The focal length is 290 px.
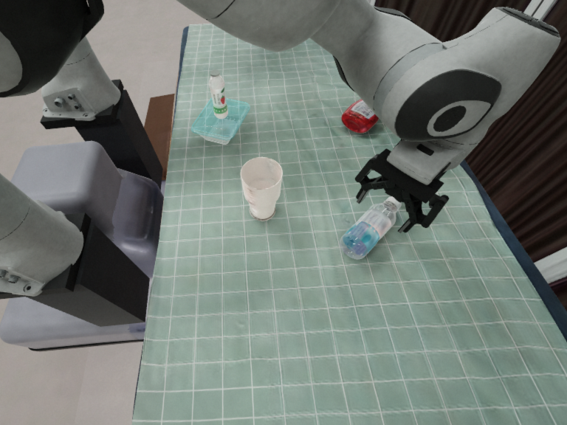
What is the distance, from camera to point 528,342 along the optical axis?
0.532 meters

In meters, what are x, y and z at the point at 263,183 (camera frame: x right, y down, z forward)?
(-0.045, -0.061, 0.611)

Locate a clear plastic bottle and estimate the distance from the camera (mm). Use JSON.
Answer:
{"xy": [373, 223], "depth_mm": 575}

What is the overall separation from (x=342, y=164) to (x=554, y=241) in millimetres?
596

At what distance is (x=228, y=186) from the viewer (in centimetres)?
67.6

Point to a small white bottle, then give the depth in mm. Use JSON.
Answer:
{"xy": [216, 97], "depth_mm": 666}

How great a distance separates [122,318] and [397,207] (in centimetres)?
77.4

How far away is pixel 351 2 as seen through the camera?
1.032ft

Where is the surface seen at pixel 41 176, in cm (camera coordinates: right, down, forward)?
(-58.5, -8.6, 62.9)

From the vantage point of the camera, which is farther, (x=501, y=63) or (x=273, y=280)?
(x=273, y=280)

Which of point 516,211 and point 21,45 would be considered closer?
point 21,45

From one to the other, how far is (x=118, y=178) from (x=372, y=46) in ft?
2.438

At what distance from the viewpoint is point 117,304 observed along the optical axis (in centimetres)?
67.9

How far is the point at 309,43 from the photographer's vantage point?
1.019m

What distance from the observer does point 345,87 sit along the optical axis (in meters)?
0.889

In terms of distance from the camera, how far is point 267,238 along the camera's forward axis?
60.8 cm

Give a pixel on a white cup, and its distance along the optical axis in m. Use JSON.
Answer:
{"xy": [257, 192], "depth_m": 0.525}

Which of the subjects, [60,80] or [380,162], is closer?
[380,162]

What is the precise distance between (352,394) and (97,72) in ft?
3.063

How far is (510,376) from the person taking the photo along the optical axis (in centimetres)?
50.2
